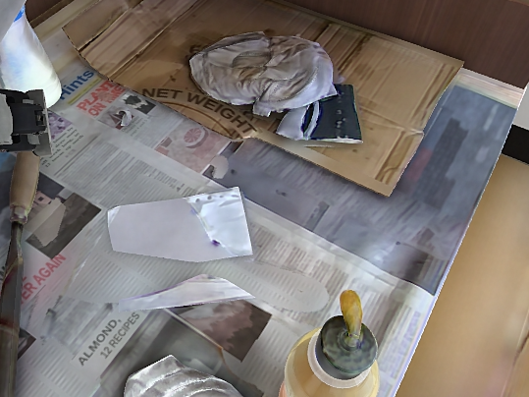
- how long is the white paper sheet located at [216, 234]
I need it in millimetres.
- approx. 136 mm
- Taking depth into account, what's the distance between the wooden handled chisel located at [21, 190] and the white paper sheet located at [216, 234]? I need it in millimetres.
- approx. 201 mm
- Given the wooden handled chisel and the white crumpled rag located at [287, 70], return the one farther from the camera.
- the white crumpled rag
